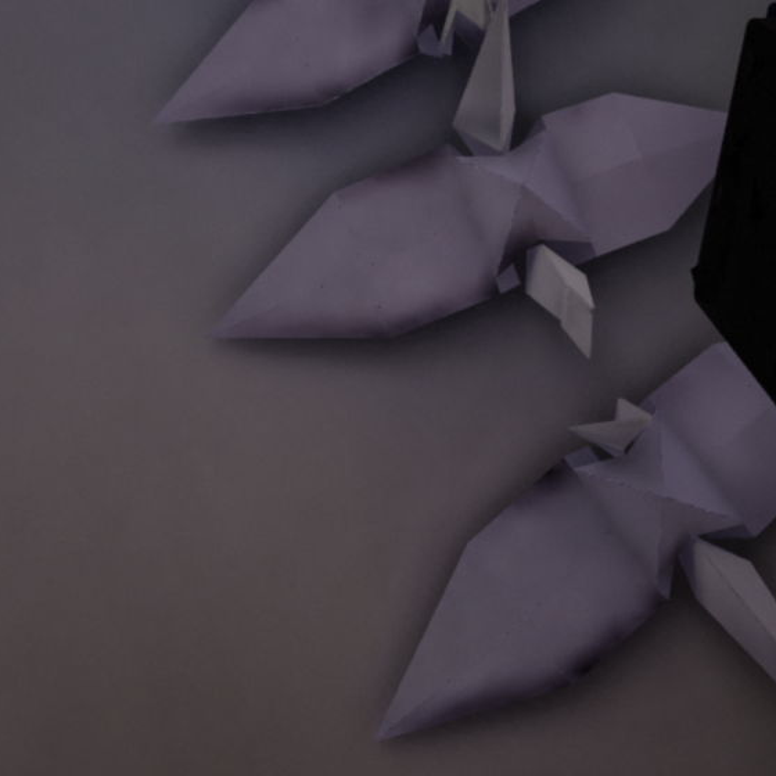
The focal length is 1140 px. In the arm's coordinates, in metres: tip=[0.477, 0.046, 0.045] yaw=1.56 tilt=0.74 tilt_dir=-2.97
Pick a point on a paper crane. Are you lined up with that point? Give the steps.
Paper crane: pixel (729, 480)
Going straight down, the gripper lands at: (284, 331)
Error right in the image ~ 0.058 m
Error up in the image ~ -0.023 m
Image right, in the arm's axes = (cos(yaw), sin(yaw)) = (cos(1.56), sin(1.56)) = (0.011, 1.000)
Image up, in the arm's axes = (-sin(yaw), cos(yaw)) = (-1.000, 0.011)
Move = error right * image right + error up * image up = 0.058 * (0.011, 1.000) + (-0.023) * (-1.000, 0.011) = (0.024, 0.058) m
Goal = tip + move = (0.477, 0.046) + (0.024, 0.058) = (0.501, 0.104) m
Length of the move = sqrt(0.024**2 + 0.058**2) = 0.063 m
Lined up (within 0.02 m)? 0.063 >= 0.02, so no
